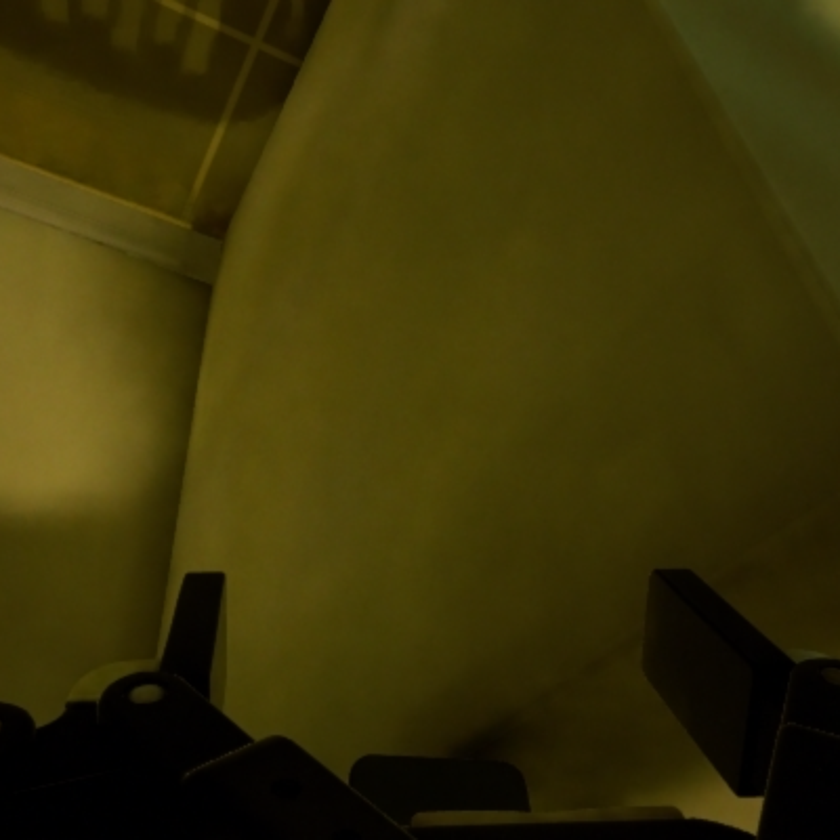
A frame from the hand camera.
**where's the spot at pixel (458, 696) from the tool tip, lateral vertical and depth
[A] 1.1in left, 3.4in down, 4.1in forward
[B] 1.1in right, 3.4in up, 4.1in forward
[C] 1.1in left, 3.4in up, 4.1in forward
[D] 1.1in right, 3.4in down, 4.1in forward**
[D]

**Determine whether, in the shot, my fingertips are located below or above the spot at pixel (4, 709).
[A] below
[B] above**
[B]

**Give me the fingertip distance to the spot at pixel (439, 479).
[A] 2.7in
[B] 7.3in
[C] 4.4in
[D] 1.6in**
[B]

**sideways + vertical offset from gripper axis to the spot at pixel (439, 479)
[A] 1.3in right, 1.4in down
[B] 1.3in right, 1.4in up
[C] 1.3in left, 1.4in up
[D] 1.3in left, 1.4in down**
[A]

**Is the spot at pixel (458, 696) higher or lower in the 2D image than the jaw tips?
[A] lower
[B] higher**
[A]

